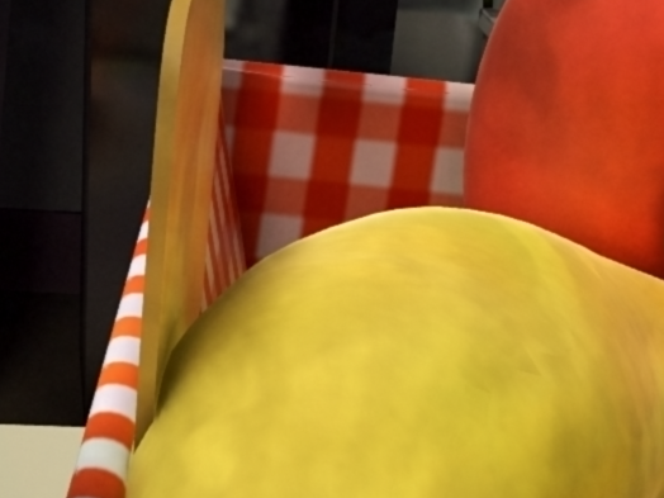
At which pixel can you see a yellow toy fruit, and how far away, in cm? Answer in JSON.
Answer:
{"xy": [479, 477], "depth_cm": 17.6}

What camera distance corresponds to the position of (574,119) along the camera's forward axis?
0.254m

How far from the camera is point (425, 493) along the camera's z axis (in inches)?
6.73

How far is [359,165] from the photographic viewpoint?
12.08 inches

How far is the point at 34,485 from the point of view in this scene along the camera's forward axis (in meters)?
0.396

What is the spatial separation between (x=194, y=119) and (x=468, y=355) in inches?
1.42

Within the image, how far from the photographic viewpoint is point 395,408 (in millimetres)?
173

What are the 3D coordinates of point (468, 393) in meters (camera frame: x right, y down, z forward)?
(0.011, 0.012, 0.179)

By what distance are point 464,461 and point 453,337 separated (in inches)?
0.50

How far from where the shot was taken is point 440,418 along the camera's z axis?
0.576 ft

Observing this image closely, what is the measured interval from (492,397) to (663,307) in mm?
64

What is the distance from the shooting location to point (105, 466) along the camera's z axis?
0.594 ft

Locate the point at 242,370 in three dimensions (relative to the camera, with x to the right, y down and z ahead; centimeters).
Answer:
(-0.7, 1.0, 17.6)

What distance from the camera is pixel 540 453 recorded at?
0.184 meters
